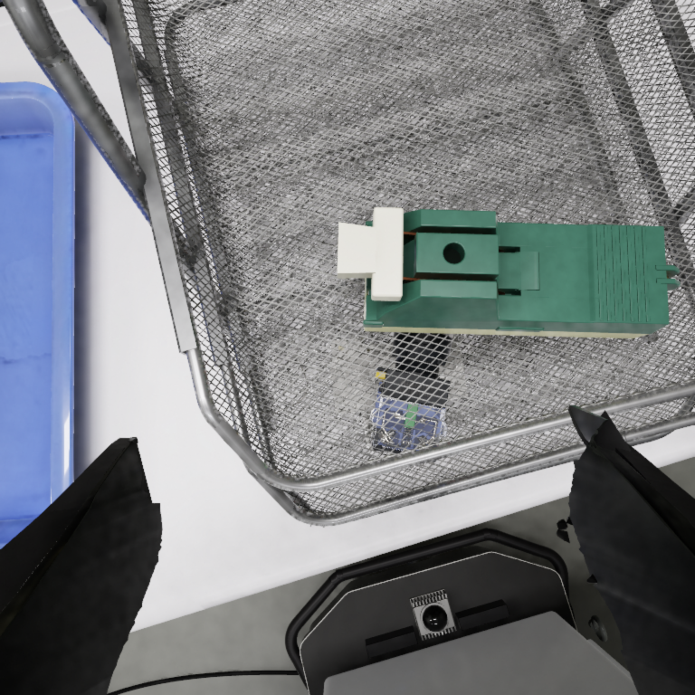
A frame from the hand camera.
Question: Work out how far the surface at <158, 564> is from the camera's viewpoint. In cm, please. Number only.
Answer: 36.3

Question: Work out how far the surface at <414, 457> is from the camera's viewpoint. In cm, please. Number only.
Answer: 22.2

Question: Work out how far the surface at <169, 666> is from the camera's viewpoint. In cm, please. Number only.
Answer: 105.7

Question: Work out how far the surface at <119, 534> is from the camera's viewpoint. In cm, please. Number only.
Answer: 9.1

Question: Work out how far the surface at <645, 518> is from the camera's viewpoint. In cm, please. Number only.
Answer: 8.3

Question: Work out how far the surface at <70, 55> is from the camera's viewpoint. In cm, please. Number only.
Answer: 15.4

